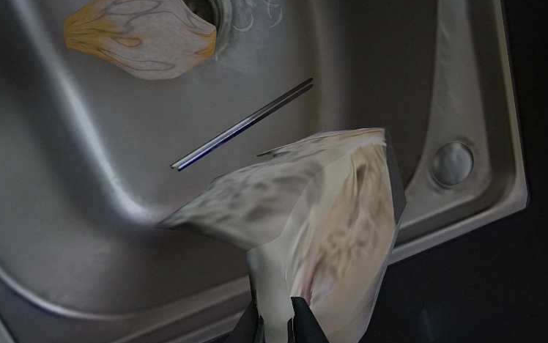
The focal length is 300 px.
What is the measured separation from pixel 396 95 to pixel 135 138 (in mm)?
298

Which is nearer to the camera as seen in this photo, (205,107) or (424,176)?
(424,176)

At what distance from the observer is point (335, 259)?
13.8 cm

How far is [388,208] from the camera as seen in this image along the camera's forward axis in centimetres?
18.4

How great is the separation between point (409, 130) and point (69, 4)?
0.378 meters

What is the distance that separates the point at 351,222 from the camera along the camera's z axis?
0.145m

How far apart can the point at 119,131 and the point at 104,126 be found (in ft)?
0.054

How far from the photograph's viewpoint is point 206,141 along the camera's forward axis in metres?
0.385

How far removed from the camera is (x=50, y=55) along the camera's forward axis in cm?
32.9

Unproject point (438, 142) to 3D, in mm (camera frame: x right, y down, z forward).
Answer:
(125, -22, 230)

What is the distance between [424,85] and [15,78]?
1.158 feet

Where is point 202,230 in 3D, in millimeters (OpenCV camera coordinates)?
(-24, 20, 101)

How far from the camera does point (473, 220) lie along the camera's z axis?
0.773 feet

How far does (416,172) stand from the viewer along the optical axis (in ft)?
0.759

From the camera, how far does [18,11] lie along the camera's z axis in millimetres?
310

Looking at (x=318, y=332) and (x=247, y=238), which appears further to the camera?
(x=247, y=238)

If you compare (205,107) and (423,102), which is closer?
(423,102)
